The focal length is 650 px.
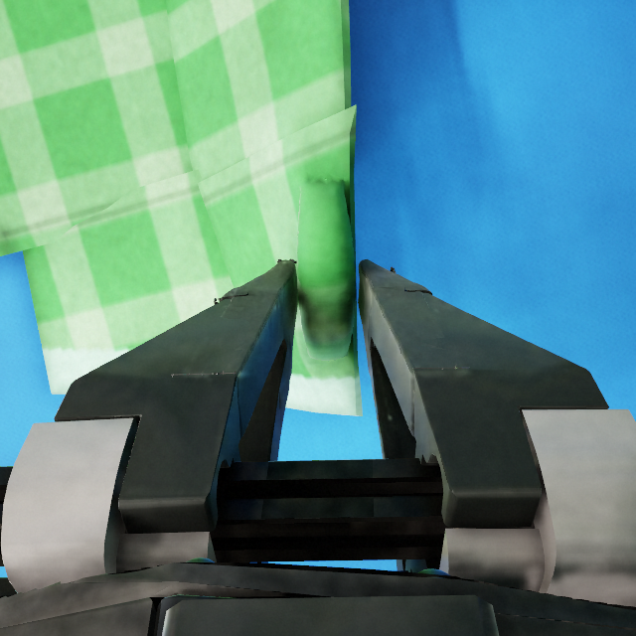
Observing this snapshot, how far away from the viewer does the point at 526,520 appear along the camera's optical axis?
2.99 inches

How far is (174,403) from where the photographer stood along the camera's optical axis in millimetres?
88

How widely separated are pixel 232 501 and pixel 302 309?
2.76 inches

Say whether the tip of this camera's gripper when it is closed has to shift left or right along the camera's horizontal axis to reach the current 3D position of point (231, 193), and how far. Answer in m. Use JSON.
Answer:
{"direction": "left", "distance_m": 0.027}

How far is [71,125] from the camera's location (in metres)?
0.20

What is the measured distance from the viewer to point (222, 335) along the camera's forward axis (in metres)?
0.11

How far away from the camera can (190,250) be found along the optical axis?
0.20 m

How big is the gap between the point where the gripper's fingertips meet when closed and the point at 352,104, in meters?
0.07

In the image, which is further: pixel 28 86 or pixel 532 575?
pixel 28 86

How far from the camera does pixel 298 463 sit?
0.295ft

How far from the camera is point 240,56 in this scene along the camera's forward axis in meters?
0.18

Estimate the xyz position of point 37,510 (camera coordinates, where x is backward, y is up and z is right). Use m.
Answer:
(-0.076, -0.022, -0.033)

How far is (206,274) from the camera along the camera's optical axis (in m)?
0.20

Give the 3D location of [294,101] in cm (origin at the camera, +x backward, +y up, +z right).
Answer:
(-16.9, 5.7, -0.6)

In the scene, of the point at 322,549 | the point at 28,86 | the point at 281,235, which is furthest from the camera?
the point at 28,86

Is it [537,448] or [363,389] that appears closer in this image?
[537,448]

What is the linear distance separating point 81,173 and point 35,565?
0.16 metres

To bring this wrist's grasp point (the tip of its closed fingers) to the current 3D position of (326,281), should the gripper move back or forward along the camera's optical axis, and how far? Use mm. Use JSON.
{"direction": "back", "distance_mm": 19}

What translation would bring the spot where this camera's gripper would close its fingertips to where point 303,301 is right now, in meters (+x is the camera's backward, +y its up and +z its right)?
(0.014, -0.008, -0.005)

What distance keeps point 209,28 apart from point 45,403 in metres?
0.14

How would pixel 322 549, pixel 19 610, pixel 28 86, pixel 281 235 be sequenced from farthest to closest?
pixel 28 86, pixel 281 235, pixel 322 549, pixel 19 610

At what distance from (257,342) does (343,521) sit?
0.117 ft

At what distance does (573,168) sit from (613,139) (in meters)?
0.01

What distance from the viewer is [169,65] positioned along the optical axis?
0.20 metres

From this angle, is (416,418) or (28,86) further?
(28,86)

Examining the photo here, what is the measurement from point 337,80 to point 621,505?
4.98 inches

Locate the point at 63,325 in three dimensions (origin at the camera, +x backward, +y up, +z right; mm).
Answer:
(-216, -2, -85)
